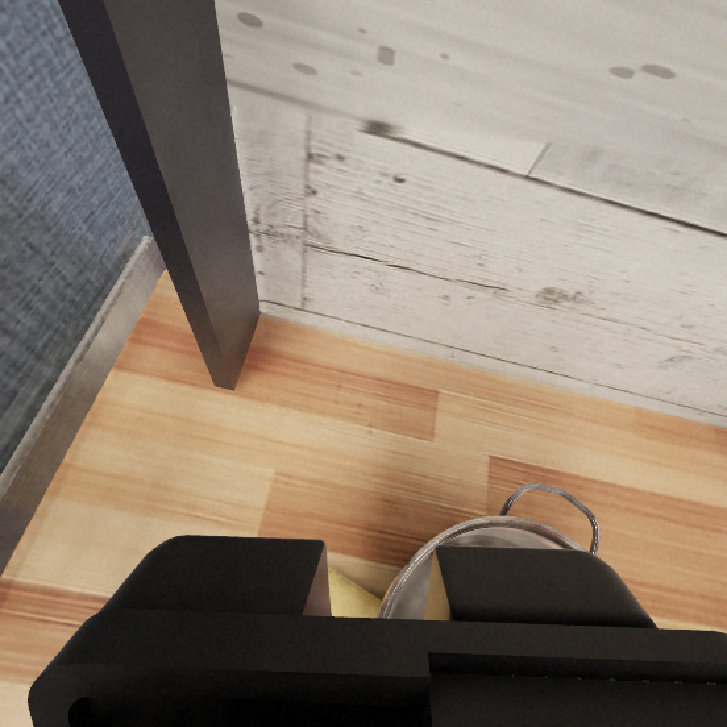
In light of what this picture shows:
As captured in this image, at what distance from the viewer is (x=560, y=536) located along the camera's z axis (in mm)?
141

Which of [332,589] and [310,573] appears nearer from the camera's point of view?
[310,573]

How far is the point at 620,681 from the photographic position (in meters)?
0.03

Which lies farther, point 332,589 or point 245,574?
point 332,589

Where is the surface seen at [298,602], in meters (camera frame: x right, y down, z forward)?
(-0.006, 0.023, 0.037)

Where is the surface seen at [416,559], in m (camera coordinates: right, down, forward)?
(0.018, 0.069, 0.130)

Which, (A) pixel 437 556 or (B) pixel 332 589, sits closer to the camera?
(A) pixel 437 556

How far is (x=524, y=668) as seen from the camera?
31mm

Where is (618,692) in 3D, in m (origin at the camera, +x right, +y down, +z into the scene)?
(0.020, 0.026, 0.029)

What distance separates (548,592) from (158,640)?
0.116ft

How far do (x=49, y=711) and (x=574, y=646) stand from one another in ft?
0.14

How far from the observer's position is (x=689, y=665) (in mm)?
30

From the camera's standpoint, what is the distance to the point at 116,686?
31 millimetres

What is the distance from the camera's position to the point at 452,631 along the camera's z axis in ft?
0.11

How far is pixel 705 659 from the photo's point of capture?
3.0cm

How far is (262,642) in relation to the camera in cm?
3.2

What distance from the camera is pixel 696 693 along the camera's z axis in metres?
0.03
